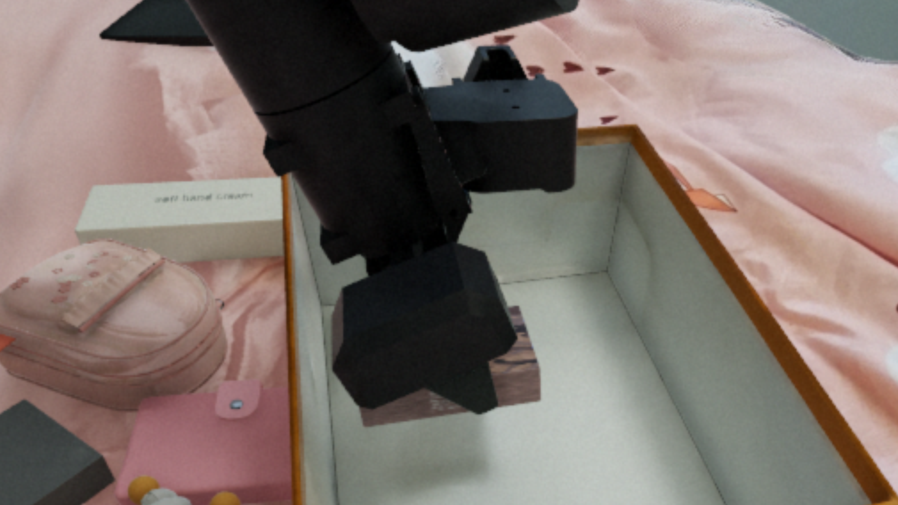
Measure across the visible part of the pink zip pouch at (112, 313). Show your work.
Real size ≈ 9.3 cm
Edge pixels: (83, 401), (134, 247)
Apparent size = √((134 - 83)² + (401 - 247)²) = 162 px
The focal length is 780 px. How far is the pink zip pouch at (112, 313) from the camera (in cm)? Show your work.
Distance from the camera = focal length × real size / apparent size = 780 × 9.3 / 162 = 44.8 cm
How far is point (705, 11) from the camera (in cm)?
80.6
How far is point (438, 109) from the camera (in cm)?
30.1
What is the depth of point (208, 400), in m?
0.422
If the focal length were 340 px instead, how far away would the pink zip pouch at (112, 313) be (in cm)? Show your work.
Distance from the camera = focal length × real size / apparent size = 340 × 9.3 / 162 = 19.5 cm
